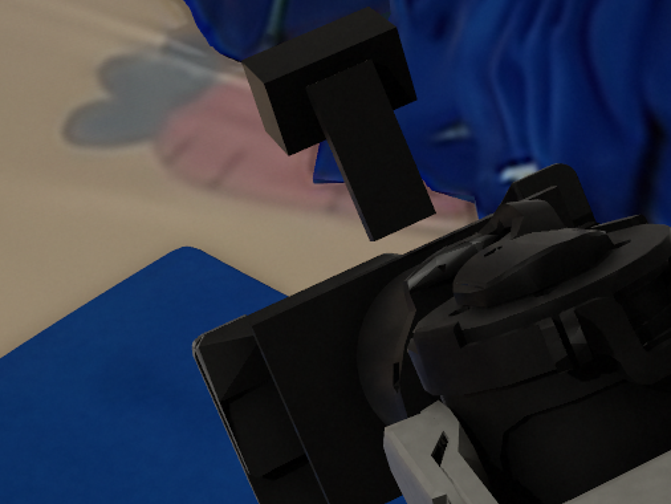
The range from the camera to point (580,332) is 0.310 meters.
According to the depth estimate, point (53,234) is 0.838 meters from the camera.
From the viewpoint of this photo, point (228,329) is 0.482 meters away.
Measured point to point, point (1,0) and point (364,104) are 0.630 meters apart.
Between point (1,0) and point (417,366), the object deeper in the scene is point (1,0).
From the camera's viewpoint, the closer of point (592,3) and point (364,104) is point (364,104).
